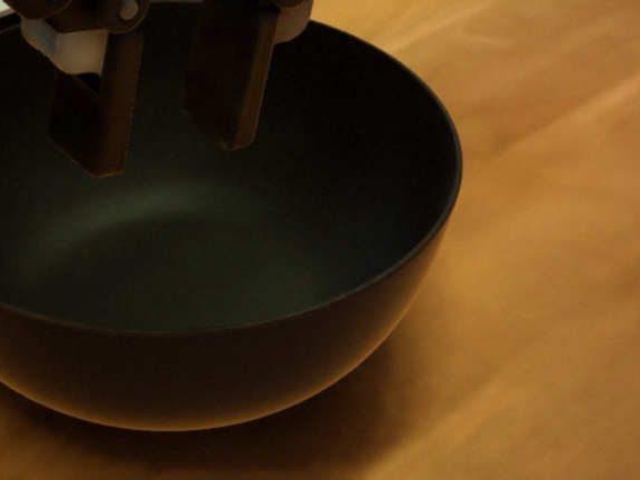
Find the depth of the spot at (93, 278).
476 mm
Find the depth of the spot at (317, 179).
499 mm
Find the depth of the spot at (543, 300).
482 mm
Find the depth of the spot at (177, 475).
415 mm
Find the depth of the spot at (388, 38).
612 mm
